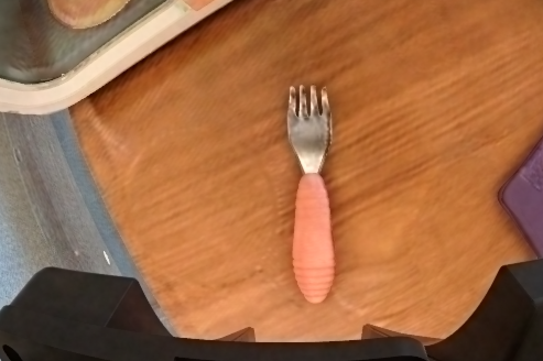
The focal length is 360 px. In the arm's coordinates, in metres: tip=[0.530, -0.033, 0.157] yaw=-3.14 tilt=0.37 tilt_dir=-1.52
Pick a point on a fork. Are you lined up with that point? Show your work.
Fork: at (312, 229)
Where the gripper would land: (307, 284)
Gap right in the image ≈ 0.003 m
Gap up in the image ≈ 0.035 m
Image right, in the arm's axes = (cos(yaw), sin(yaw)) = (cos(-3.14), sin(-3.14)) = (-1.000, -0.002)
Image up, in the arm's axes = (-sin(yaw), cos(yaw)) = (0.002, -1.000)
Move = gap right · image right + gap up · image up = 0.003 · (-1.000, -0.002) + 0.035 · (0.002, -1.000) = (-0.003, -0.035) m
Goal = tip + move = (0.530, -0.033) + (-0.003, -0.035) = (0.527, -0.068) m
Length of the move = √((-0.003)² + (-0.035)²) = 0.035 m
Lined up (within 0.02 m)? 0.035 ≥ 0.02, so no
